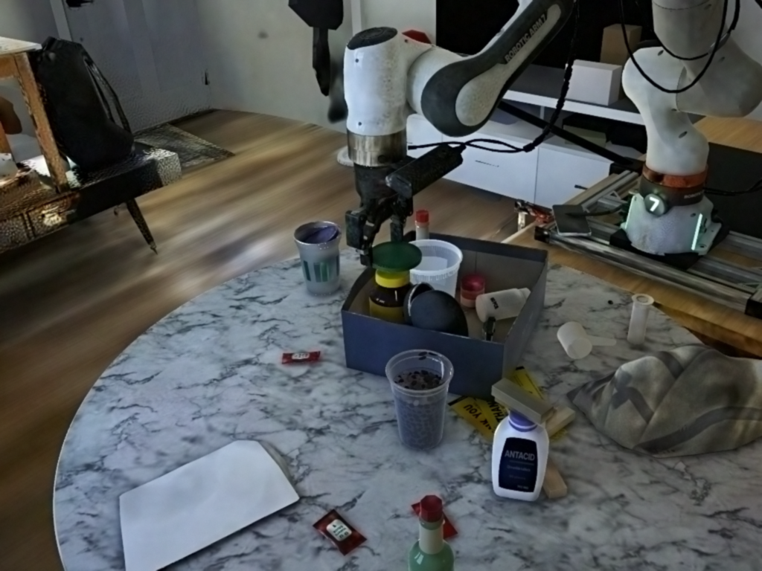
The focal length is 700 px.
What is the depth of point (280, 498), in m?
0.922
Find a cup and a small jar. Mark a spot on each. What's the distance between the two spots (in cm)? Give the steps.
Cup: at (324, 268), depth ≈ 133.5 cm
Small jar: at (470, 282), depth ≈ 128.4 cm
Gap across the image ≈ 27.5 cm
Depth gap = 133.5 − 128.4 = 5.1 cm
Straight-line distance = √(gap across the image² + depth gap²) = √(27.5² + 5.1²) = 28.0 cm
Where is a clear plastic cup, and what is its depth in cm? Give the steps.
Position in the image: (425, 429)
Edges: (414, 349), (436, 445)
Apparent span = √((436 − 414)² + (445 − 349)²) = 98 px
Real span ≈ 14.0 cm
Depth = focal length × real span ÷ apparent span = 700 × 14.0 ÷ 98 = 100.0 cm
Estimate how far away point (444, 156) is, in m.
1.021
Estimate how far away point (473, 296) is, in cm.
128.5
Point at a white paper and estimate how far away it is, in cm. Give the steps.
Position in the image: (149, 516)
Edges: (122, 540), (286, 463)
Apparent span = √((286 − 122)² + (540 − 463)²) = 181 px
Real span ≈ 23.0 cm
Depth = focal length × real span ÷ apparent span = 700 × 23.0 ÷ 181 = 89.0 cm
